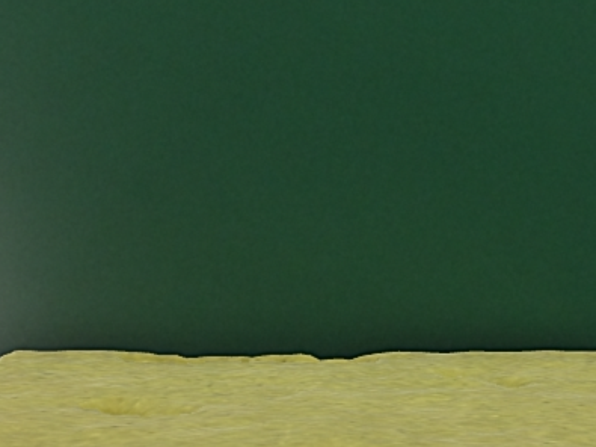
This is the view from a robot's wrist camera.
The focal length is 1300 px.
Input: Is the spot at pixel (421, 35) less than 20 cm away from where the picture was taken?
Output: yes
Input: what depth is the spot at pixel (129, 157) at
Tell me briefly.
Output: Close to 13.1 cm.
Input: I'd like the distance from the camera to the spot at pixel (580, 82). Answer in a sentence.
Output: It's about 12.9 cm away.
